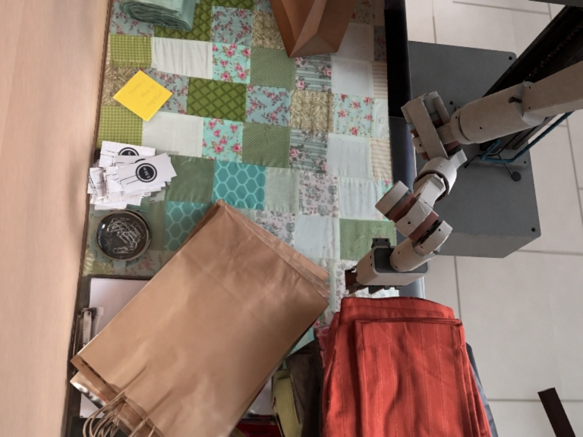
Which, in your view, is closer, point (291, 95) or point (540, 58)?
point (291, 95)

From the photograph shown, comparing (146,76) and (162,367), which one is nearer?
(162,367)

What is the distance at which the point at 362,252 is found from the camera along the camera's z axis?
1.255 m

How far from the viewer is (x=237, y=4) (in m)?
1.381

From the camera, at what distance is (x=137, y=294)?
1.104 metres

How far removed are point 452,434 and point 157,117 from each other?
734 mm

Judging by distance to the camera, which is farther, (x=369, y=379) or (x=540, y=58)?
(x=540, y=58)

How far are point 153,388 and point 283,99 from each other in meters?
0.587

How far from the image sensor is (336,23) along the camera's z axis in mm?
1298

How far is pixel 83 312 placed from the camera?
111.9 centimetres

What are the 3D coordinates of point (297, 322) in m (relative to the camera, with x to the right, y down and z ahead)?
(0.010, 0.167, 1.125)

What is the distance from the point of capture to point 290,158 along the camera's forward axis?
50.77 inches

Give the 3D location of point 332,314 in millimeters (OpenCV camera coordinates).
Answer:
(70, 166, 1205)

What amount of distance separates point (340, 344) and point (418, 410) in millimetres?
151

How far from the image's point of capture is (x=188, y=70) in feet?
4.298

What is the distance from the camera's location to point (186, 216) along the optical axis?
3.978 feet

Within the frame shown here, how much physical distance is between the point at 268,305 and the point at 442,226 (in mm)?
371
